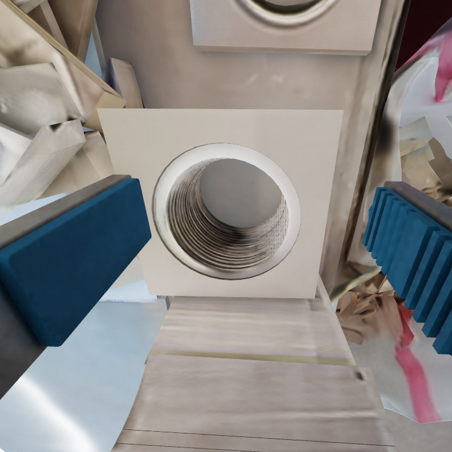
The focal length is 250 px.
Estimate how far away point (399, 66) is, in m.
0.486
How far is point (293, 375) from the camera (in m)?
0.134
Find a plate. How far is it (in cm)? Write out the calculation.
Pixel: (228, 27)
Edge pixels: (190, 9), (379, 9)
Apparent span = 379 - 190 = 189 px
Actual span: about 12.4 cm
Depth = focal length * actual span / apparent span = 250 * 12.4 / 189 = 16.4 cm
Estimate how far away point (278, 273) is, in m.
0.175
